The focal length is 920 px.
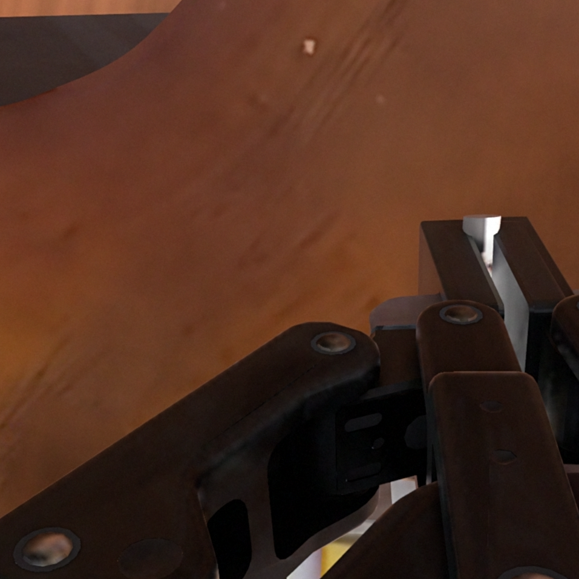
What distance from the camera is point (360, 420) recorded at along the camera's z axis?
12.1cm

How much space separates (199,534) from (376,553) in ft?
0.06

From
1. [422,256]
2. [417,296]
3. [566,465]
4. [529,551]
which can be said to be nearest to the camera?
[529,551]

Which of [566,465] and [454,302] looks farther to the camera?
[454,302]

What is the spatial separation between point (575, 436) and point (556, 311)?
0.02 meters

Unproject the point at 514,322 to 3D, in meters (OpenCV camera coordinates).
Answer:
(0.036, 0.005, 0.145)

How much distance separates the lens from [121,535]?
0.293 ft

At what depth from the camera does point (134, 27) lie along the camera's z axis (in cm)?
89.2

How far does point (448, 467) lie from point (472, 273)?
0.199 feet

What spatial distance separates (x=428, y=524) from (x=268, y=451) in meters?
0.03

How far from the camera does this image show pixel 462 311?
0.412 feet

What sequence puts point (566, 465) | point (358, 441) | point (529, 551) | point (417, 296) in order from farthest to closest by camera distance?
point (417, 296)
point (358, 441)
point (566, 465)
point (529, 551)

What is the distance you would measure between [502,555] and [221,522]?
0.145 ft

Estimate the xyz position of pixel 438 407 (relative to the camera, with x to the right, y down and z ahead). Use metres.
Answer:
(0.016, 0.013, 0.100)

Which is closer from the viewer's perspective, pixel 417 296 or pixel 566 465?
pixel 566 465

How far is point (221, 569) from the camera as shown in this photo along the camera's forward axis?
0.368 feet

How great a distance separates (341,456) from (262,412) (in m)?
0.02

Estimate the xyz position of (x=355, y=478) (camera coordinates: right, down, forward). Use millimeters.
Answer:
(9, 26, 125)

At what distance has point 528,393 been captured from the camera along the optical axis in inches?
3.95

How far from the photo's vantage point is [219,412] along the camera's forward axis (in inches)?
4.27

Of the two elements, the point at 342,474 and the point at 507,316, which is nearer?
the point at 342,474

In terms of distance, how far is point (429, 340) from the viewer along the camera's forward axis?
12.0 centimetres

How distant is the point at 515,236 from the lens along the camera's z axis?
15.8 cm
